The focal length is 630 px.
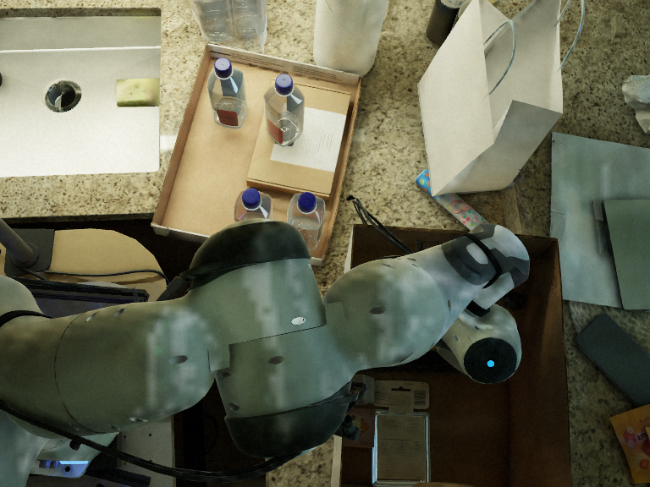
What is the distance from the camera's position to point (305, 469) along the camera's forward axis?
3.538 feet

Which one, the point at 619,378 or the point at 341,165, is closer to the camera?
the point at 619,378

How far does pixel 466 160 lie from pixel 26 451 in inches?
28.13

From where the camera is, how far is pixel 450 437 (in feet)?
3.627

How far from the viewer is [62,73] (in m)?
1.439

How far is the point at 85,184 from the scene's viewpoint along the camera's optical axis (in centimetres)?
121.2

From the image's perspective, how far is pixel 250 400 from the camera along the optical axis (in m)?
0.531

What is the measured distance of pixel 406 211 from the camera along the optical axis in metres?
1.233

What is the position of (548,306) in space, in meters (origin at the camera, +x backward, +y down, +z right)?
(-0.975, 0.097, 0.344)

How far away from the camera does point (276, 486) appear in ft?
3.503

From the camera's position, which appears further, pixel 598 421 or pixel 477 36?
pixel 598 421

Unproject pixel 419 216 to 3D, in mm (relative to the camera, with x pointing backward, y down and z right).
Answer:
(-1232, -54, 184)

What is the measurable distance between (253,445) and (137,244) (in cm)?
67.3

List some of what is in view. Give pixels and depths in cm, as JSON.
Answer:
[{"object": "dark mobile phone", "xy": [603, 336], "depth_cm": 104.7}, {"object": "white paper bag", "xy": [493, 77], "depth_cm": 115.7}, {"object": "water bottle", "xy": [234, 96], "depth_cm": 114.3}]

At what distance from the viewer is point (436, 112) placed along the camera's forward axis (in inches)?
44.92

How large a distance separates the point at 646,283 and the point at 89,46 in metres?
1.266

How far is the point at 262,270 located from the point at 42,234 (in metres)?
0.723

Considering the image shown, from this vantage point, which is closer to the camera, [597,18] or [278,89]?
[278,89]
